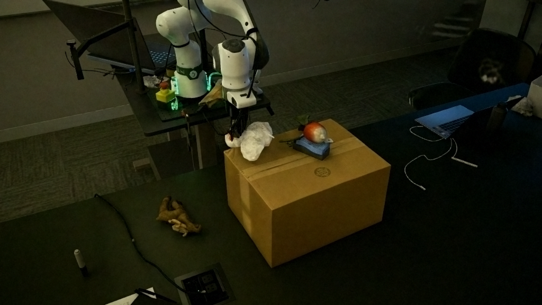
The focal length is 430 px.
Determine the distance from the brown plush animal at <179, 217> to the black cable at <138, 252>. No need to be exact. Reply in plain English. I get 18 cm.
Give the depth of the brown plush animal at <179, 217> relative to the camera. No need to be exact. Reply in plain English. The camera is 156 cm from the brown plush animal at <179, 217>.
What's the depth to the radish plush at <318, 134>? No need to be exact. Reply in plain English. Depth: 144 cm.
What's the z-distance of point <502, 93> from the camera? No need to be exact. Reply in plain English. Roughly 246 cm.
